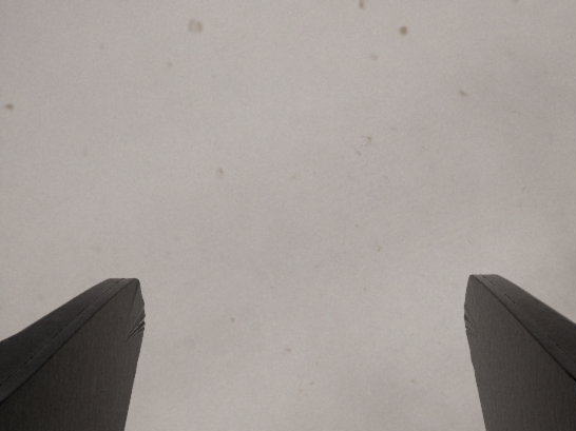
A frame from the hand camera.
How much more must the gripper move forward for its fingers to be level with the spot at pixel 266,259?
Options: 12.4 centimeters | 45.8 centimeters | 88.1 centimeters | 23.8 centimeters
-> 12.4 centimeters
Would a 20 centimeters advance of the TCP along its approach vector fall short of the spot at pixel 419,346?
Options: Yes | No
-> No
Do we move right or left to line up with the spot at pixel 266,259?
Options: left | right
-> left
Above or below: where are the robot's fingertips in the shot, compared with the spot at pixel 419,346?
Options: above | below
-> above
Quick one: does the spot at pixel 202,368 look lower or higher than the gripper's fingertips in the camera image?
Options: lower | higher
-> lower
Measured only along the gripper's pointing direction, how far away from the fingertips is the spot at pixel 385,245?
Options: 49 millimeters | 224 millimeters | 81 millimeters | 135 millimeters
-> 135 millimeters
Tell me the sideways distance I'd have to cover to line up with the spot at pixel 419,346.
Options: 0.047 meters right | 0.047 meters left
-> 0.047 meters right
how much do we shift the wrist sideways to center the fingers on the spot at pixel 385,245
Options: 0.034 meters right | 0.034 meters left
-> 0.034 meters right
